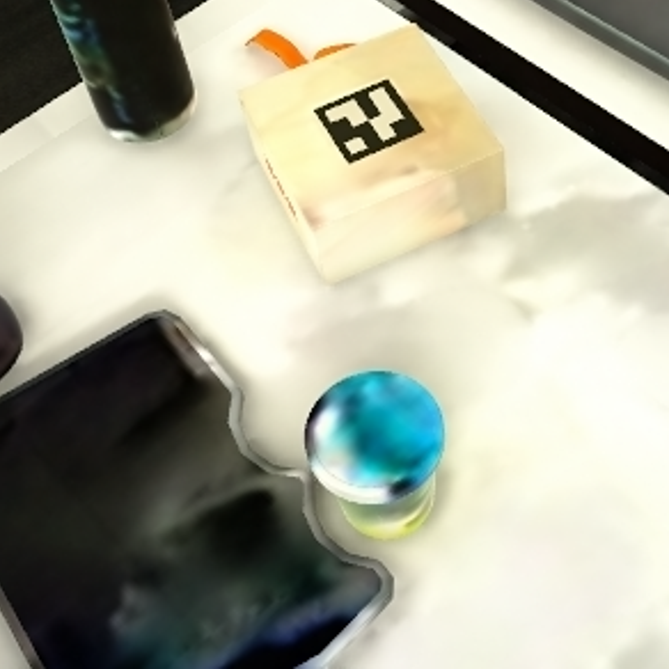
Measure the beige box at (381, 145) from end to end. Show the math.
Physical size ≈ 14.0 cm
Endpoints: (275, 191), (473, 106)
Apparent size = √((473 - 275)² + (191 - 106)²) = 215 px
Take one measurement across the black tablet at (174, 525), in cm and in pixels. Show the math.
Physical size ≈ 16.4 cm
Endpoints: (6, 620), (279, 466)
Apparent size = √((279 - 6)² + (620 - 466)²) = 313 px
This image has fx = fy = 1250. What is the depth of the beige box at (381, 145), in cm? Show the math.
Depth = focal length × physical size / apparent size = 1250 × 14.0 / 215 = 81.4 cm
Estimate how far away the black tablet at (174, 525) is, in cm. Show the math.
Depth = focal length × physical size / apparent size = 1250 × 16.4 / 313 = 65.5 cm
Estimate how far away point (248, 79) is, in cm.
91.2
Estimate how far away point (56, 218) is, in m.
0.843
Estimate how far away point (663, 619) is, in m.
0.647
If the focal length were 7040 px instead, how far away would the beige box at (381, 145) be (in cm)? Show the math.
Depth = focal length × physical size / apparent size = 7040 × 14.0 / 215 = 458.4 cm
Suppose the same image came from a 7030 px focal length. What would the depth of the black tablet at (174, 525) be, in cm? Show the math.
Depth = focal length × physical size / apparent size = 7030 × 16.4 / 313 = 368.3 cm
